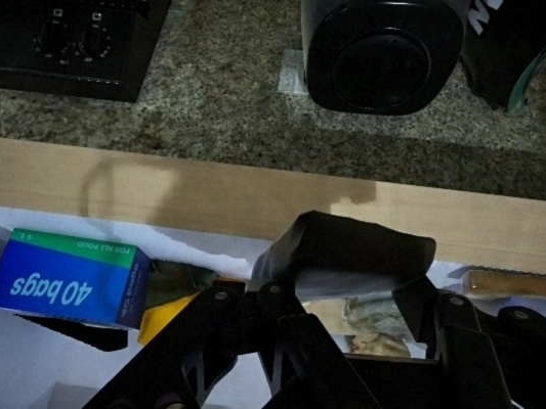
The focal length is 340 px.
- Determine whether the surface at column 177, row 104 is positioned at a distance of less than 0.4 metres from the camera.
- No.
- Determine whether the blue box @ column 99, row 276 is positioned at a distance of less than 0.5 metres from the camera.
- Yes.
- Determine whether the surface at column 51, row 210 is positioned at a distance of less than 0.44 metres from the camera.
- Yes.
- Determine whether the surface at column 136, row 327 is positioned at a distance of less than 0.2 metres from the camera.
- No.
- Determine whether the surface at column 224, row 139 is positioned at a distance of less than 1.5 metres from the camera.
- Yes.
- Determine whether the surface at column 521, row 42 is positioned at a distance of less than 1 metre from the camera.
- Yes.
